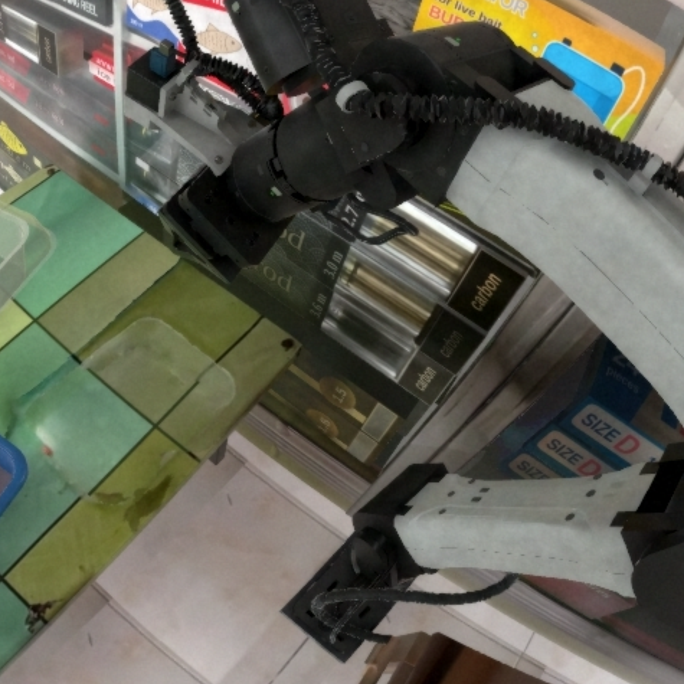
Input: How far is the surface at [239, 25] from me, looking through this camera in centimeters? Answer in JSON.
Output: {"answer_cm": 25.4}
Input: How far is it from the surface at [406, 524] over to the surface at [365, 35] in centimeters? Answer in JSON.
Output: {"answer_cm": 31.8}
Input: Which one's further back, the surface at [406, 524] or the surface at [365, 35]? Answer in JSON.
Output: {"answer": "surface at [406, 524]"}
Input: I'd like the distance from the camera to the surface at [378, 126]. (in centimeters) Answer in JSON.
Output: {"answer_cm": 20.5}
